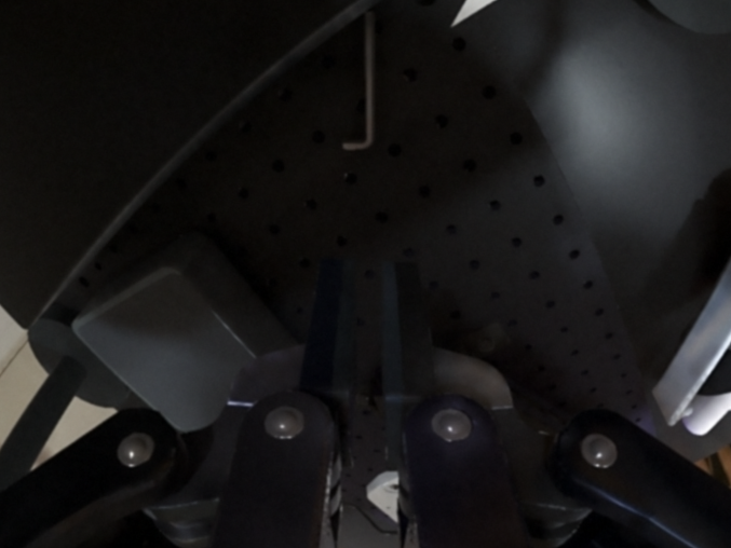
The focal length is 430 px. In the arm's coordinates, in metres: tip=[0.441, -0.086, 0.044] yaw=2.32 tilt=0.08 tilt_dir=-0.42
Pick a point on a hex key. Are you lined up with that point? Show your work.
Hex key: pixel (370, 97)
Going straight down, the gripper lands at: (387, 140)
Error right in the picture ≈ -0.006 m
Error up in the picture ≈ 0.021 m
Picture right, in the arm's axes = (cos(yaw), sin(yaw)) = (cos(2.32), sin(2.32)) = (-0.681, 0.732)
Picture up, in the arm's axes = (-sin(yaw), cos(yaw)) = (-0.732, -0.681)
Move = error right × picture right + error up × picture up = -0.006 × (-0.681, 0.732) + 0.021 × (-0.732, -0.681) = (-0.011, -0.019) m
New position = tip + move = (0.441, -0.086) + (-0.011, -0.019) = (0.430, -0.105) m
Distance to move = √((-0.011)² + (-0.019)²) = 0.022 m
Lined up (within 0.02 m)? 0.022 ≥ 0.02, so no
